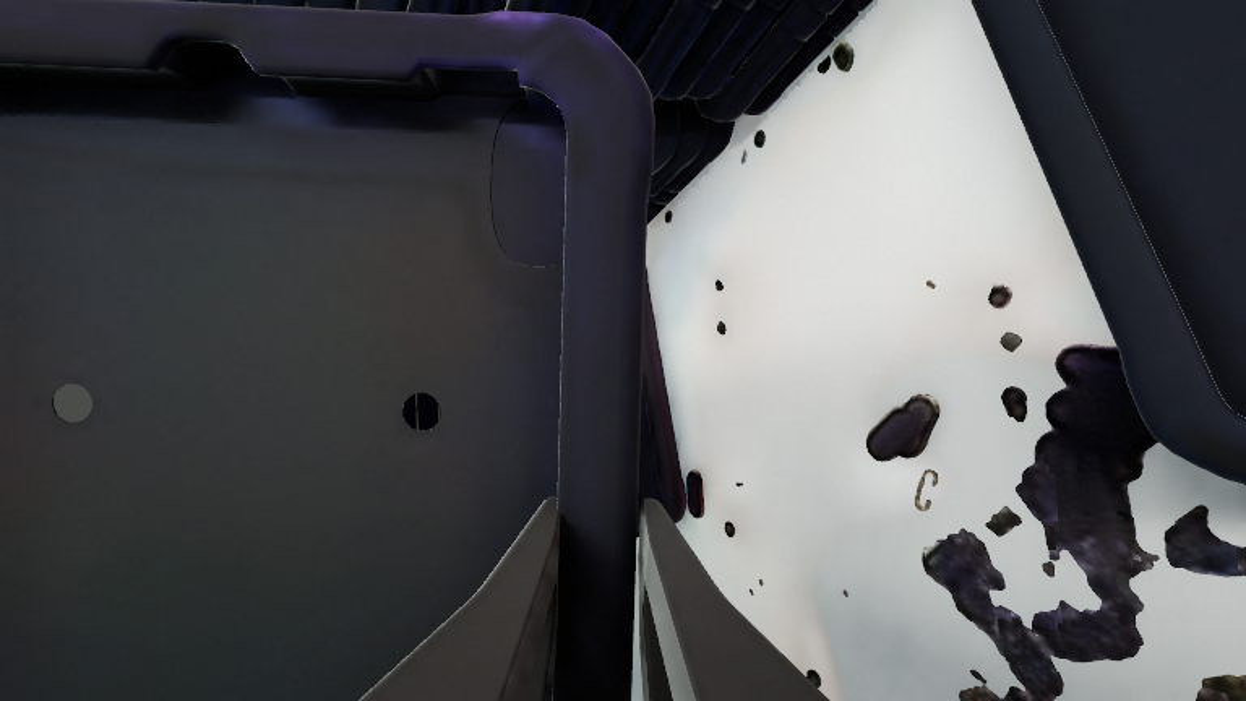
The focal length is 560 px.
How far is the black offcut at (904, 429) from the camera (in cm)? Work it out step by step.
True size ≈ 2.1 cm
Endpoints: (887, 412), (924, 449)
Size in pixels = √((924 - 887)² + (449 - 412)²) = 52 px
Depth = focal length · true size / size in pixels = 560 · 2.1 / 52 = 22.6 cm
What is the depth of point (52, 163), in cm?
10.4
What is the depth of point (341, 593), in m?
0.109
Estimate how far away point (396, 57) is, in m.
0.092
